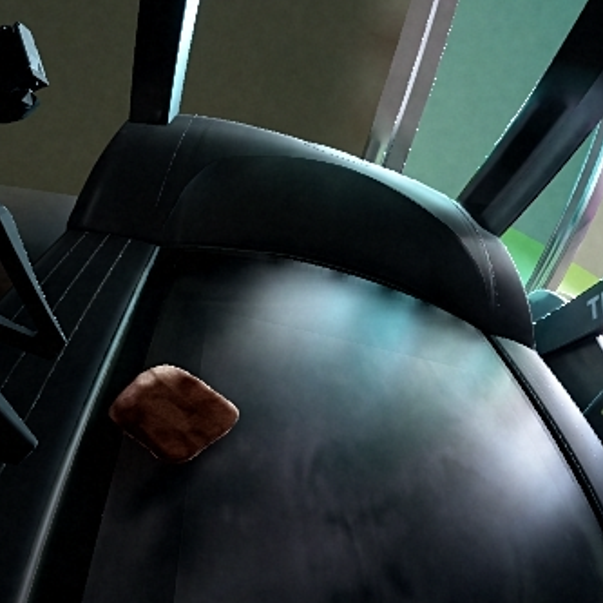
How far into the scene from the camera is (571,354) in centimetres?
116.4

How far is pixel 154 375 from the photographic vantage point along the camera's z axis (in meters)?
0.342

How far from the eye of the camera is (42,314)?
0.561 feet

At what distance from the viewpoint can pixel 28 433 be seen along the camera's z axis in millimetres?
109

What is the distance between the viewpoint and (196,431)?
31.2cm

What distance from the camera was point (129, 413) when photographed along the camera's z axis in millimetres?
299

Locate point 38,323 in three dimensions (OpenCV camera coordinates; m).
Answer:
(-0.129, 0.009, 0.172)

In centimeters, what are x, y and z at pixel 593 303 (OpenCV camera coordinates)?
(94.1, -1.7, 108.1)

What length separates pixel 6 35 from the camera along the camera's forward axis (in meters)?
0.087

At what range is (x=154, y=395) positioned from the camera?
1.063 feet

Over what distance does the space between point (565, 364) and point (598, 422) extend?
25.1 centimetres

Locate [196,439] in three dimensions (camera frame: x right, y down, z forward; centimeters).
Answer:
(-8.3, 11.1, 30.6)

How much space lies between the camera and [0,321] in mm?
166
